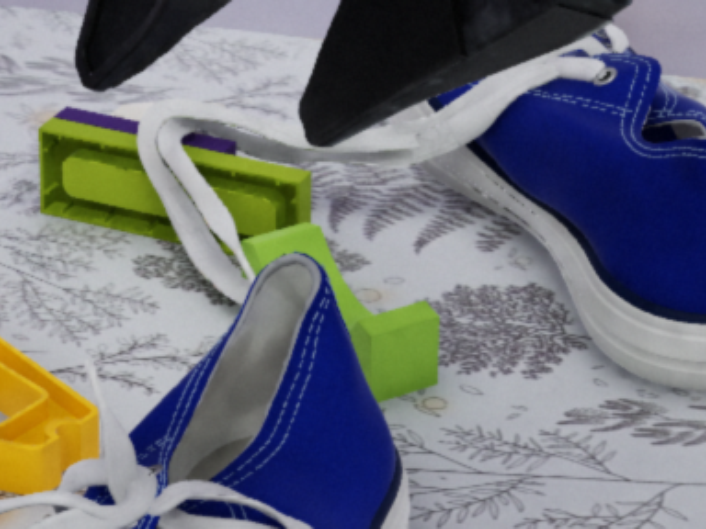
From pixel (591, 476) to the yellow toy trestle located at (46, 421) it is 16.1 cm.
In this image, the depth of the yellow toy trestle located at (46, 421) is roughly 102.2 cm.
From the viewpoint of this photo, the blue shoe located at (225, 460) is 98.6 cm away.
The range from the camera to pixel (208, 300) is 111.2 cm.
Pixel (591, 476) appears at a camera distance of 101.7 cm.
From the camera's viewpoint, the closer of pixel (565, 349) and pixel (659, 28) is pixel (565, 349).
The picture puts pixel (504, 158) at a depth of 113.3 cm.
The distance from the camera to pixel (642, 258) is 105.4 cm.
